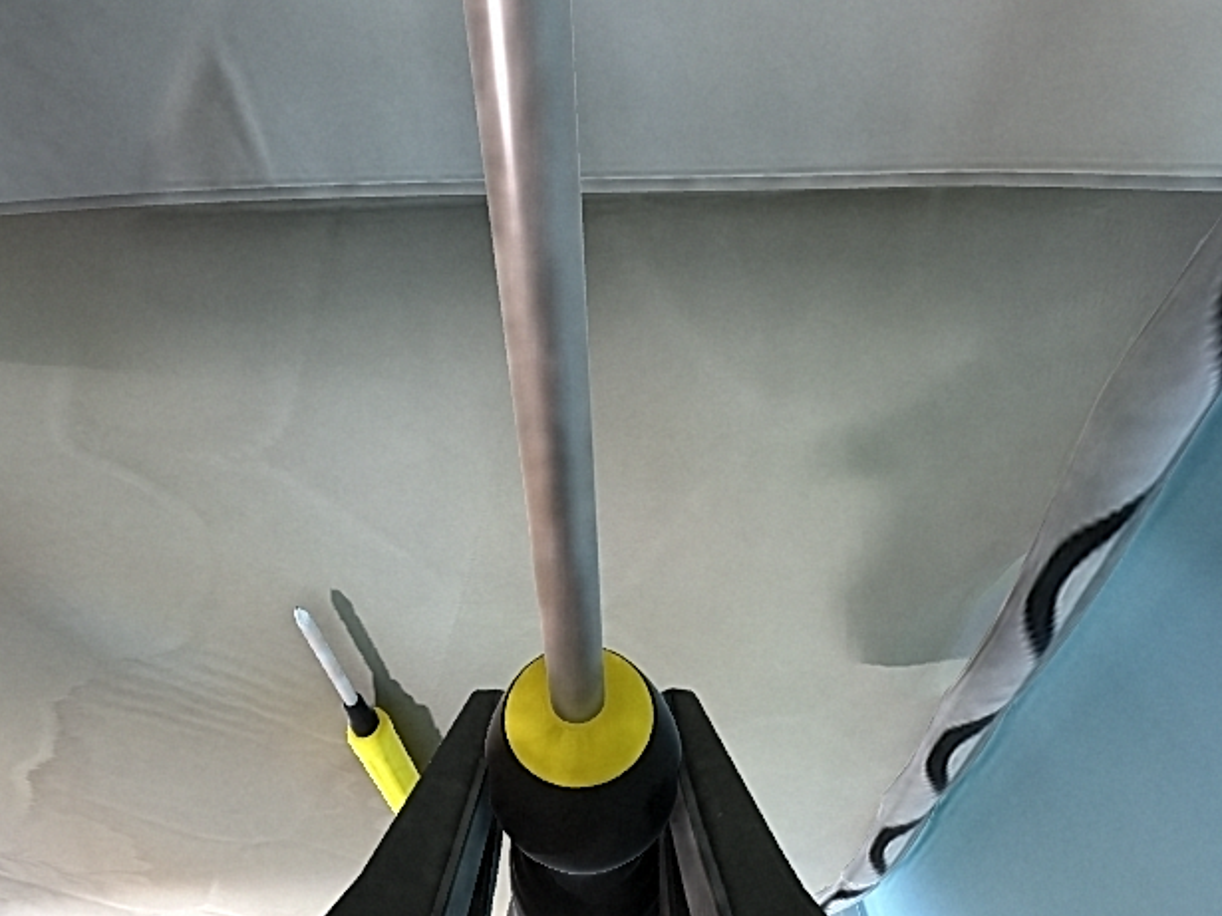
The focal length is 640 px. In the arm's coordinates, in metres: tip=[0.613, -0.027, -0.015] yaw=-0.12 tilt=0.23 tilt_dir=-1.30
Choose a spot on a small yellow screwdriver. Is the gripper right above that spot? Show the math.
Small yellow screwdriver: at (368, 744)
Going straight down, the gripper lands at: (559, 417)
Offset right in the picture ≈ -0.066 m
Offset up in the picture ≈ -0.135 m
Picture right, in the arm's axes = (cos(yaw), sin(yaw)) = (cos(-0.12), sin(-0.12)) = (0.993, -0.120)
Picture up, in the arm's axes = (-sin(yaw), cos(yaw)) = (0.120, 0.993)
Move = offset right × picture right + offset up × picture up = -0.066 × (0.993, -0.120) + (-0.135) × (0.120, 0.993) = (-0.082, -0.126) m
New position = tip + move = (0.613, -0.027) + (-0.082, -0.126) = (0.531, -0.153) m
Length of the move = √((-0.082)² + (-0.126)²) = 0.150 m
Lined up (within 0.02 m)? 0.150 ≥ 0.02, so no
